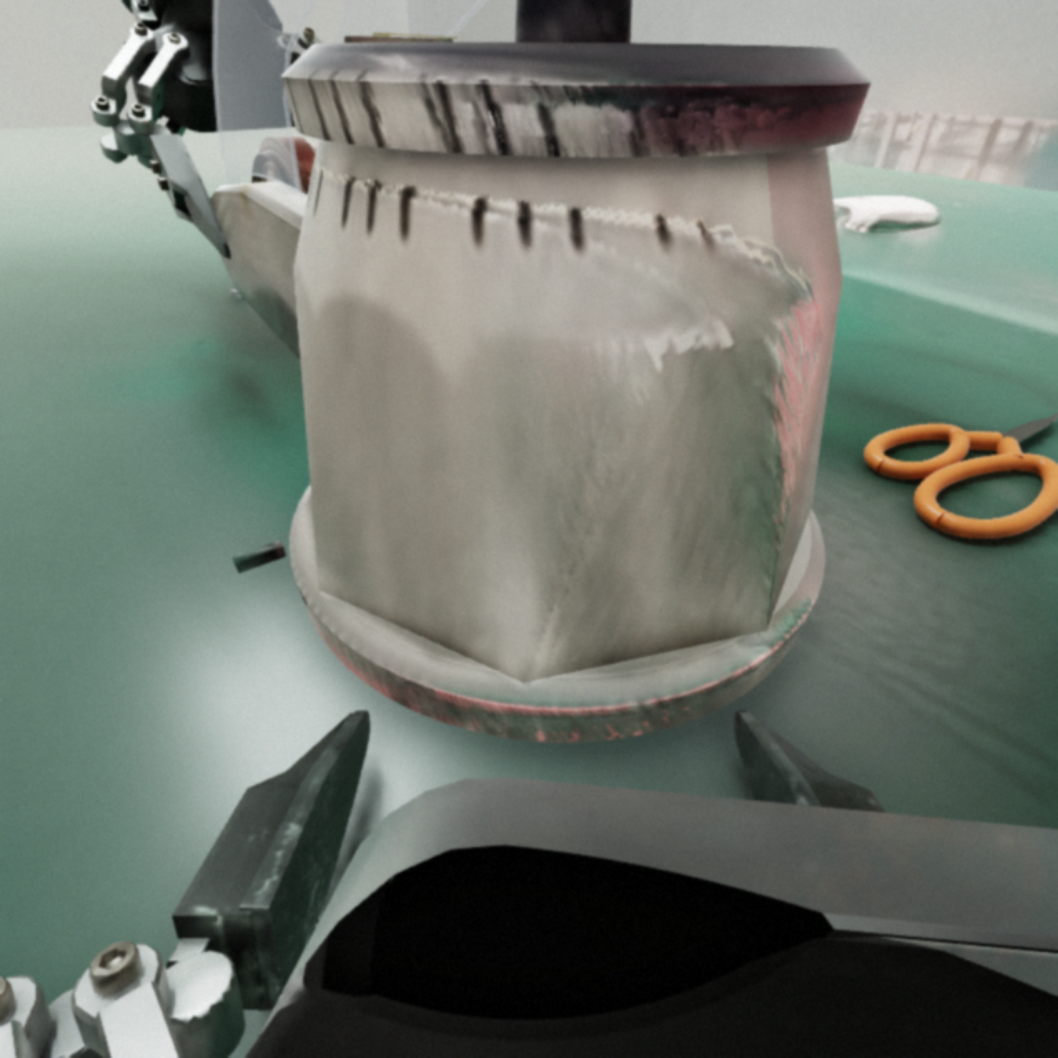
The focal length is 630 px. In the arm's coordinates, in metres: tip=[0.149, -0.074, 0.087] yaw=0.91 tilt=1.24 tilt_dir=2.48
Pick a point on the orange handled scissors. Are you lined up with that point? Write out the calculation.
Orange handled scissors: at (1021, 522)
Spot straight below the gripper: (548, 727)
Gap right in the picture ≈ 0.171 m
Gap up in the picture ≈ 0.082 m
Picture right, in the arm's axes = (cos(yaw), sin(yaw)) = (cos(0.91), sin(0.91)) = (0.614, 0.790)
Picture up, in the arm's axes = (-sin(yaw), cos(yaw)) = (-0.790, 0.614)
Move = gap right * picture right + gap up * picture up = 0.171 * (0.614, 0.790) + 0.082 * (-0.790, 0.614) = (0.040, 0.185) m
Target = tip + move = (0.149, -0.074) + (0.040, 0.185) = (0.189, 0.111) m
Length of the move = sqrt(0.040^2 + 0.185^2) = 0.189 m
Lined up (within 0.02 m)? 0.189 >= 0.02, so no
